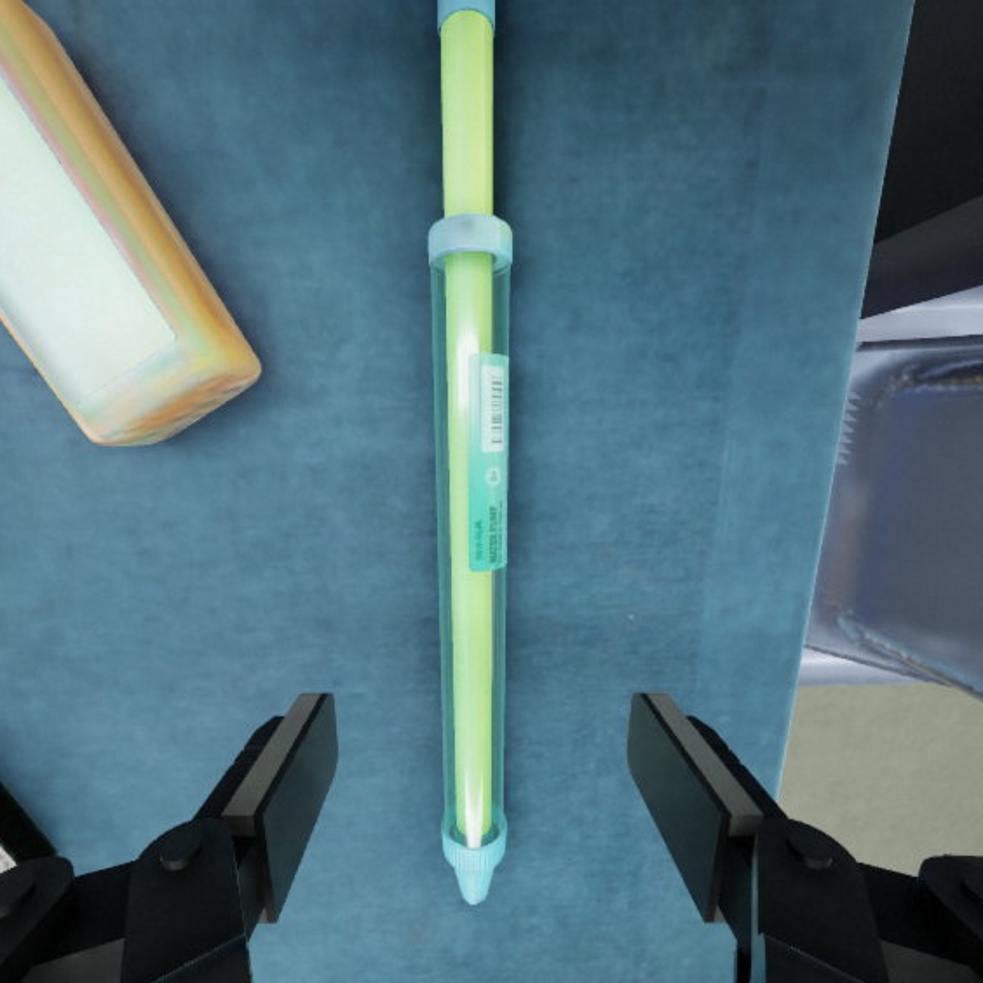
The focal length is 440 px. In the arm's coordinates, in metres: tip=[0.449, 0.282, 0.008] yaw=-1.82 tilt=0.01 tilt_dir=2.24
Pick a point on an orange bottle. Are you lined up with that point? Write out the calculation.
Orange bottle: at (67, 260)
Where the gripper would land: (477, 612)
Offset right in the image ~ -0.128 m
Offset up in the image ~ 0.120 m
Image right, in the arm's axes = (cos(yaw), sin(yaw)) = (cos(-1.82), sin(-1.82)) = (-0.247, -0.969)
Image up, in the arm's axes = (-sin(yaw), cos(yaw)) = (0.969, -0.247)
Move = offset right * image right + offset up * image up = -0.128 * (-0.247, -0.969) + 0.120 * (0.969, -0.247) = (0.148, 0.094) m
Goal = tip + move = (0.449, 0.282) + (0.148, 0.094) = (0.597, 0.376) m
Length of the move = sqrt(0.148**2 + 0.094**2) = 0.175 m
Lined up (within 0.02 m)? 0.175 >= 0.02, so no
